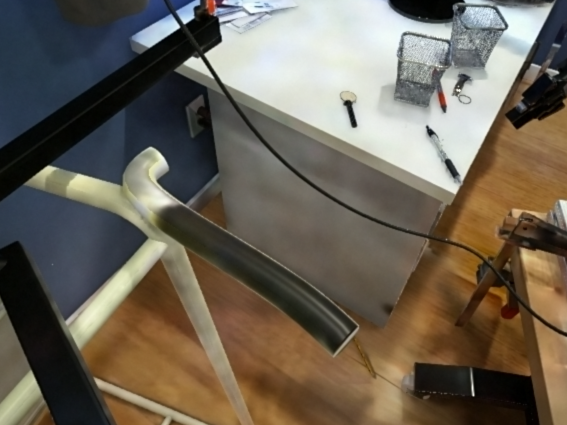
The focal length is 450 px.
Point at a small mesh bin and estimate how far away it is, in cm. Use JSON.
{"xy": [418, 99], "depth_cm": 87.0}
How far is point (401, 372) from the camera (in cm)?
124.5
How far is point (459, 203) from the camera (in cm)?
166.8
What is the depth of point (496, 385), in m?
1.089
